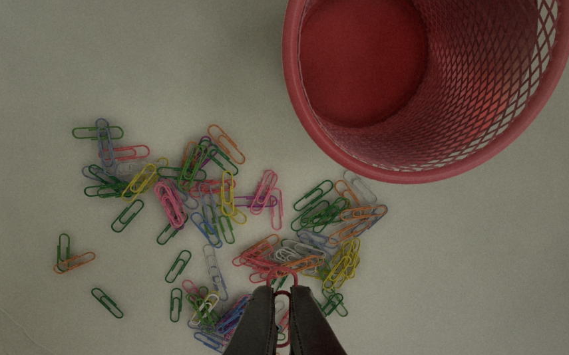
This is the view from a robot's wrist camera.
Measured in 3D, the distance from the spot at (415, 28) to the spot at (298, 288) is 0.17 meters.
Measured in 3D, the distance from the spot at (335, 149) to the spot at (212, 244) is 0.14 meters.
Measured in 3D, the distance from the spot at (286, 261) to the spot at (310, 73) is 0.12 meters.
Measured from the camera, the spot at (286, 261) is 0.23 meters away.
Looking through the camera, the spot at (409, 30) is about 0.19 meters away.
